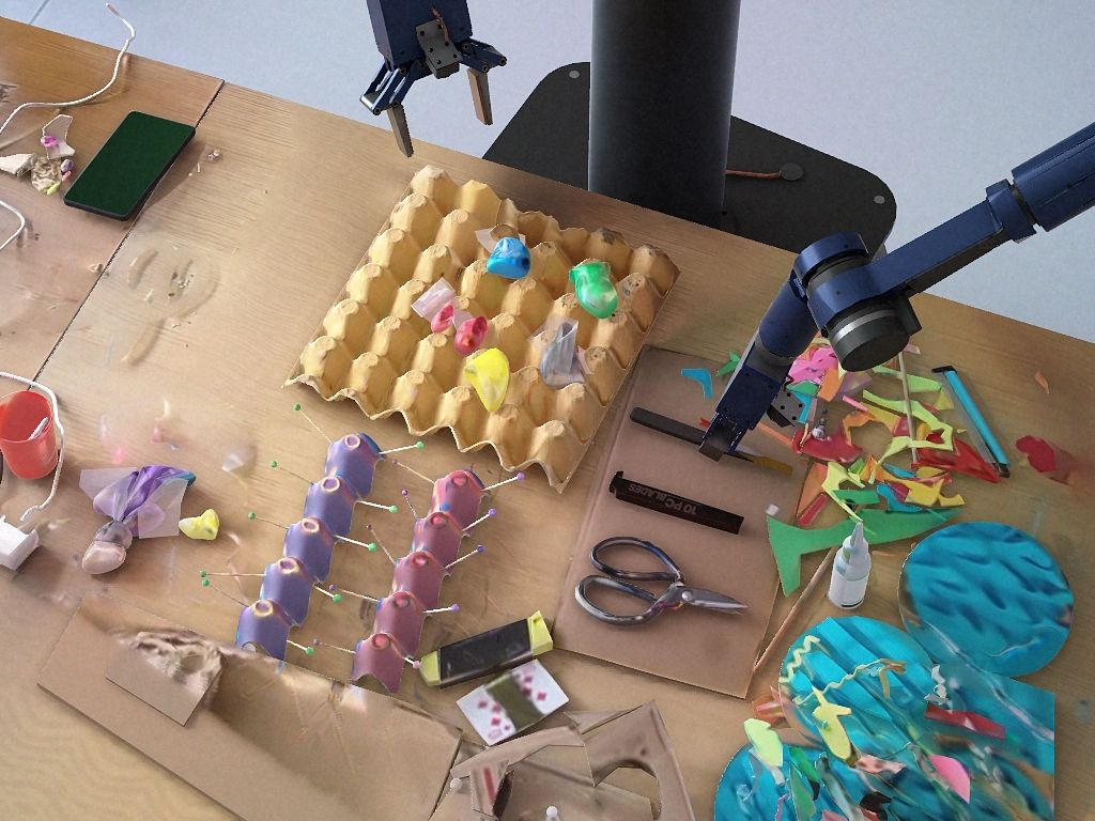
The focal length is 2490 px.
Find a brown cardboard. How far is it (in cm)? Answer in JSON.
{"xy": [648, 734], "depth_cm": 217.6}
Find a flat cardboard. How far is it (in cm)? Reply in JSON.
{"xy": [262, 703], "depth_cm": 224.1}
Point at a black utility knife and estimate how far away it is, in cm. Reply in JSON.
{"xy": [650, 418], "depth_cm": 240.8}
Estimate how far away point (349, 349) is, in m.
2.46
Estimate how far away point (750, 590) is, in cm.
231.3
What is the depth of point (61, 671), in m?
2.26
